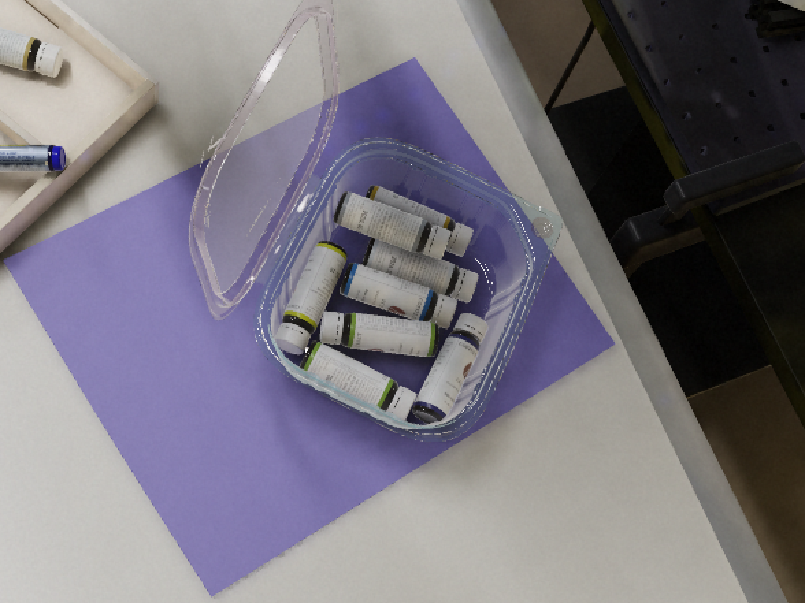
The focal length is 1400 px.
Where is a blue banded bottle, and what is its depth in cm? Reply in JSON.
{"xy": [403, 300], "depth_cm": 93.5}
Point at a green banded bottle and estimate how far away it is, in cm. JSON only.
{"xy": [411, 343], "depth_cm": 92.7}
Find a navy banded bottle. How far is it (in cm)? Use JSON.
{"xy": [436, 383], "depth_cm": 91.8}
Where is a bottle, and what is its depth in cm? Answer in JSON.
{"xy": [412, 234], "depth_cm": 93.6}
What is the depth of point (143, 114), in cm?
97.3
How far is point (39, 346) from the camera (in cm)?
91.0
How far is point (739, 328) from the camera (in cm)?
168.8
